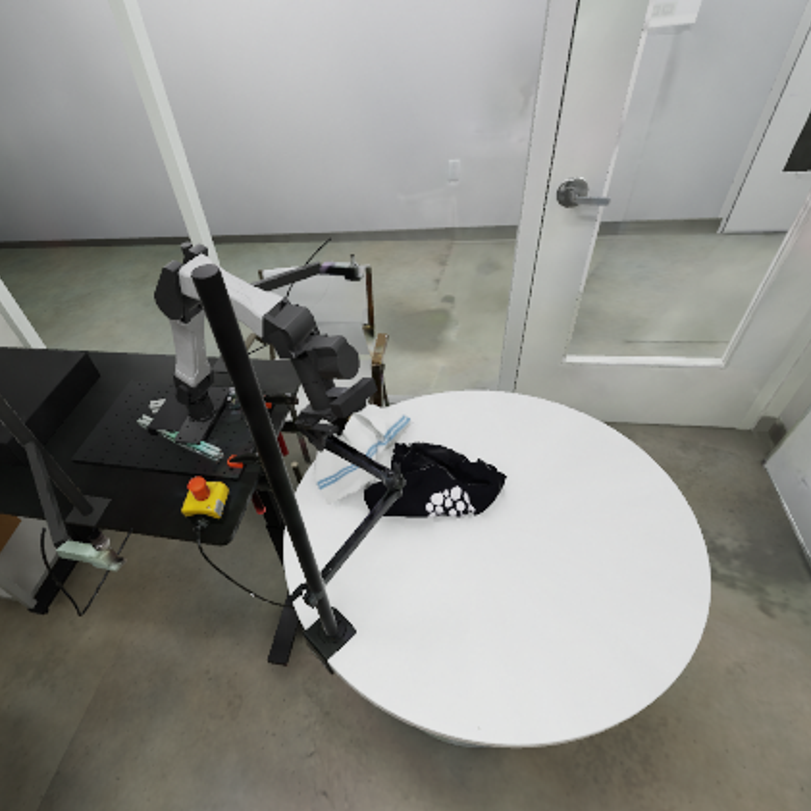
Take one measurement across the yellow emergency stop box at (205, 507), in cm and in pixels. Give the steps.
Actual size: about 10.6 cm
Edges: (187, 518), (231, 493)
Apparent size = sqrt((231 - 187)^2 + (518 - 493)^2) = 51 px
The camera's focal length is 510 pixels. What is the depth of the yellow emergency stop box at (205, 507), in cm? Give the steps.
Depth = focal length * actual size / apparent size = 510 * 10.6 / 51 = 106.0 cm
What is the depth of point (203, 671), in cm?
172.7
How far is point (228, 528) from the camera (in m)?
1.088
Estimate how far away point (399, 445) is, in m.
1.318
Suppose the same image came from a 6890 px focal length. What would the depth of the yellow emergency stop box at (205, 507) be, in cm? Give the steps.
Depth = focal length * actual size / apparent size = 6890 * 10.6 / 51 = 1432.0 cm
